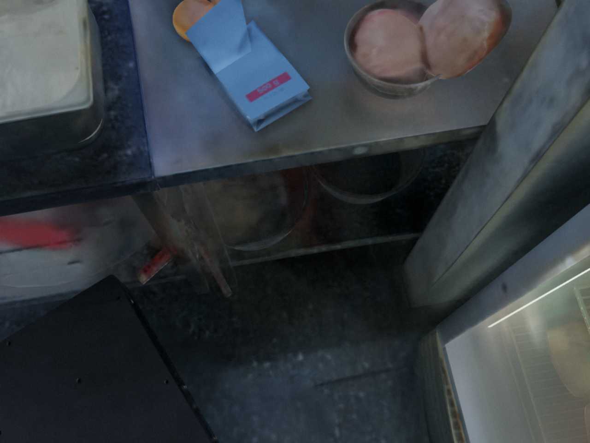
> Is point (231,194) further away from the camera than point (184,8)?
yep
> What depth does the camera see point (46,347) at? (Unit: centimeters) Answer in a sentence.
I'd estimate 117.2 cm.
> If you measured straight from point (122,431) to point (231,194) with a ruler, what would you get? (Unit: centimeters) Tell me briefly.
About 62.1 cm, straight-line.
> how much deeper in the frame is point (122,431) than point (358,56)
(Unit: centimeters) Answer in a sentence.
Depth difference is 27.2 cm.
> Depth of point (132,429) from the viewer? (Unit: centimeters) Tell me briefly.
Maybe 110.8 cm.
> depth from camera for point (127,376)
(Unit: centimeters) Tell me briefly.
About 114.9 cm from the camera.
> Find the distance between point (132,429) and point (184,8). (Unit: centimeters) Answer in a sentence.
I'd say 85.2 cm.
